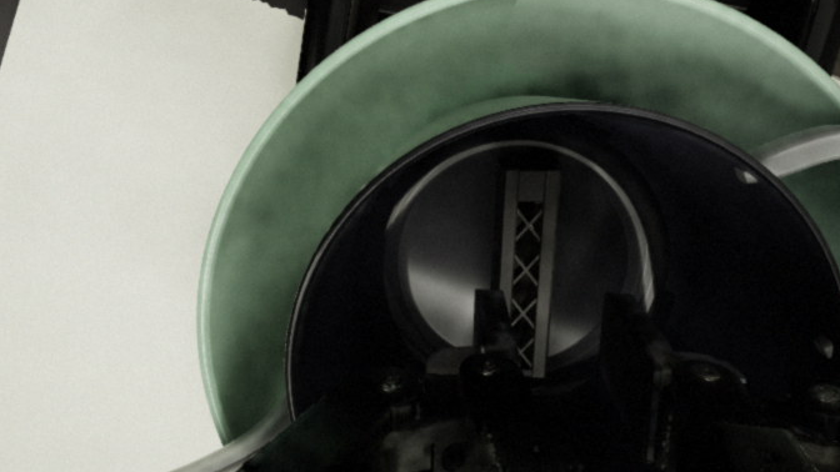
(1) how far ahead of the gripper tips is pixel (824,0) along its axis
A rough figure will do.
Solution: Looking down the gripper's axis, the fingertips are behind pixel (824,0) by 4 cm.
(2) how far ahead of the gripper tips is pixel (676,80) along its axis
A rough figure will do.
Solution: Looking down the gripper's axis, the fingertips are behind pixel (676,80) by 2 cm.
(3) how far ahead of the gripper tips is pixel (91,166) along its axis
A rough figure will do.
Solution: Looking down the gripper's axis, the fingertips are behind pixel (91,166) by 7 cm.
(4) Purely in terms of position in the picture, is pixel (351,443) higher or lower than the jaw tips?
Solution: Pixel (351,443) is lower in the picture.
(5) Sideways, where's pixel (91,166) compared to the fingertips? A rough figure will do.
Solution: In the left-right direction, pixel (91,166) is displaced from the claw by 15 cm left.
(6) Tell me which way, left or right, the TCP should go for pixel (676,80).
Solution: Pixel (676,80) is positioned to the gripper's right.
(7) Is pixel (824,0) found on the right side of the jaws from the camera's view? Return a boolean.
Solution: true
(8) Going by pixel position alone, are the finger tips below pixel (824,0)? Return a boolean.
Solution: True.
